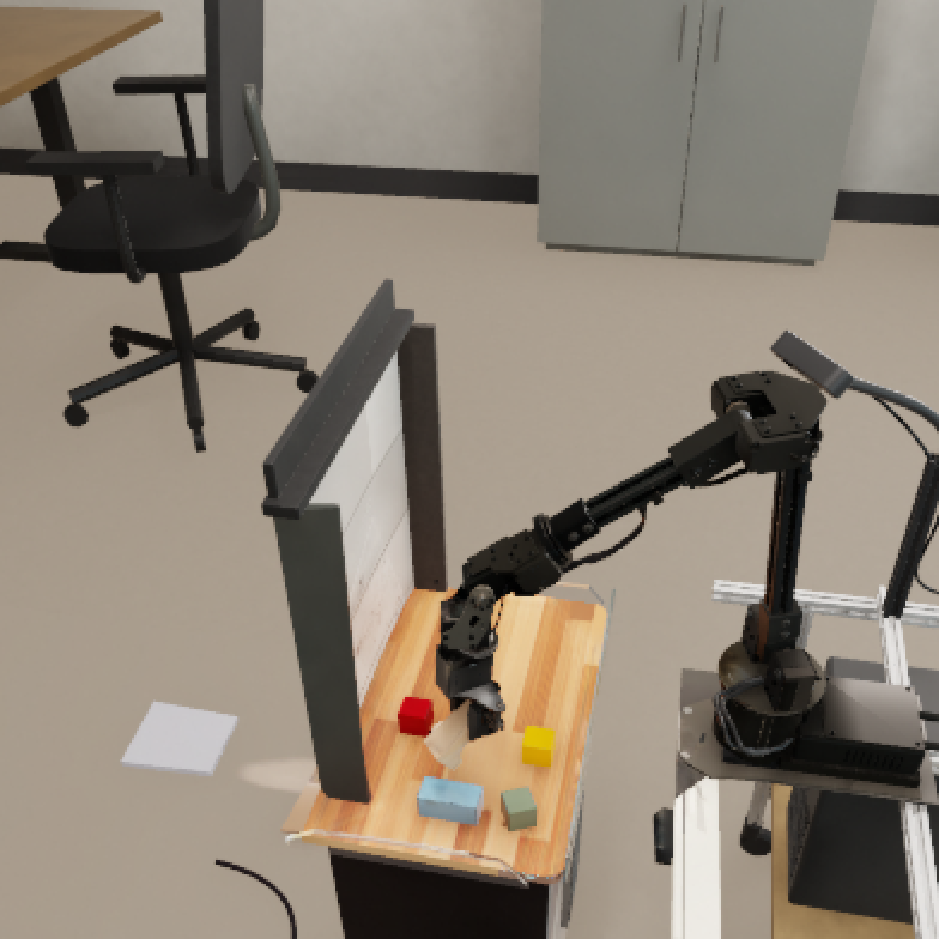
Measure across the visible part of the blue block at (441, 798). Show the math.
Physical size ≈ 6.5 cm
Opposite edges: (417, 794), (483, 806)
Size in pixels = √((483 − 417)² + (806 − 794)²) = 67 px
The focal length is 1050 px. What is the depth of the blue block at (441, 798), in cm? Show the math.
Distance = focal length × physical size / size in pixels = 1050 × 6.5 / 67 = 101.9 cm
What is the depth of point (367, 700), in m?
1.163
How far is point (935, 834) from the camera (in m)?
1.228
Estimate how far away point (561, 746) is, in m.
1.106
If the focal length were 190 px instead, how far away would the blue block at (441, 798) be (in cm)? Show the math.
Distance = focal length × physical size / size in pixels = 190 × 6.5 / 67 = 18.4 cm
